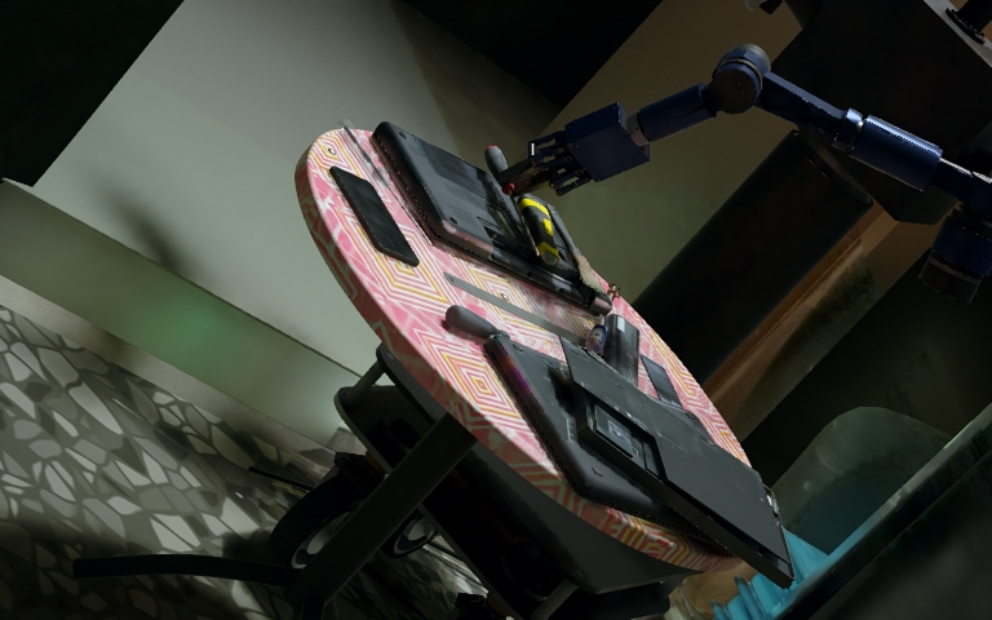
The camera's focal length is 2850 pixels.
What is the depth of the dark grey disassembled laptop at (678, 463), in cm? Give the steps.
True size ≈ 32.8 cm
Endpoints: (571, 384), (787, 543)
Size in the image = √((787 - 571)² + (543 - 384)²) = 268 px
Depth = focal length · true size / size in the image = 2850 · 32.8 / 268 = 348.8 cm
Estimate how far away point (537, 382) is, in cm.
335.9
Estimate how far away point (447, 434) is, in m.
3.623
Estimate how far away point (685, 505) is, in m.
3.340
